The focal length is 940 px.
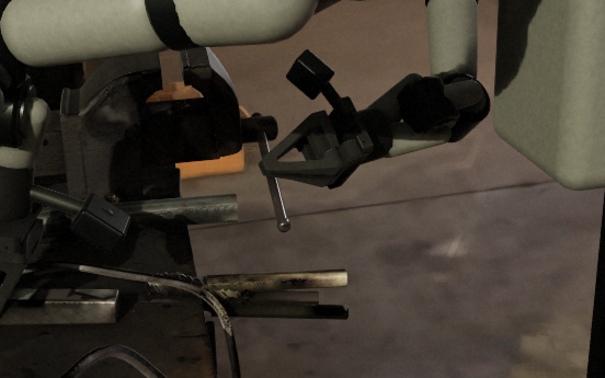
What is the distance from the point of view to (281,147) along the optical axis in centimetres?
97.8

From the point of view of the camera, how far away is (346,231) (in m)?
2.901

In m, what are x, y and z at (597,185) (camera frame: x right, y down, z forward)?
(0.258, -0.003, 0.833)

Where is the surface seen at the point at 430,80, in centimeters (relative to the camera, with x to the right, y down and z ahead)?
(13.8, -11.7, 101.9)

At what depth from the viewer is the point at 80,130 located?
98.9cm

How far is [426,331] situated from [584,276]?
528 mm

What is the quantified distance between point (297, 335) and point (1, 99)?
175.7 centimetres

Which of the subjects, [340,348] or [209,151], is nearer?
[209,151]

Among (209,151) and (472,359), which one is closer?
(209,151)

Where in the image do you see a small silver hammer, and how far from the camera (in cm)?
(102, 306), 80.4 cm

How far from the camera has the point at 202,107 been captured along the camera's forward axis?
104.6cm

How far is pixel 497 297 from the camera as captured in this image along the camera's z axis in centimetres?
251.6

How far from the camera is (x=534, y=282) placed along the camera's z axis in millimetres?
2586

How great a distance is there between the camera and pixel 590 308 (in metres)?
2.454

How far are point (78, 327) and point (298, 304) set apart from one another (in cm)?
19.8

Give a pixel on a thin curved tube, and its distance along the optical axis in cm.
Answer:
(220, 311), 83.3 cm

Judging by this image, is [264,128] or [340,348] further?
[340,348]

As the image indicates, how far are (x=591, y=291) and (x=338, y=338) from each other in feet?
2.311

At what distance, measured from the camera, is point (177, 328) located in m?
0.800
